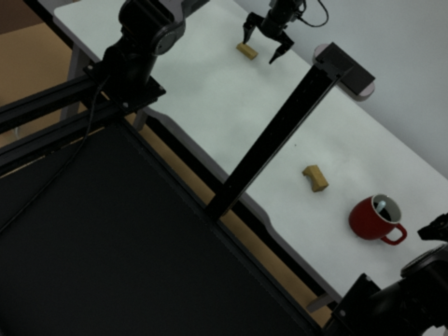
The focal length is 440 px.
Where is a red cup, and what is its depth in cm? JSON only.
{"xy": [369, 231], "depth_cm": 97.8}
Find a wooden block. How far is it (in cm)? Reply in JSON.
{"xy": [315, 176], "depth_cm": 105.0}
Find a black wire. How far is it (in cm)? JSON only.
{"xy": [18, 213], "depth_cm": 64.9}
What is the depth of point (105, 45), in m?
1.142
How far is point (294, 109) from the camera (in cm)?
55.9
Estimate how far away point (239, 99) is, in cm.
117.6
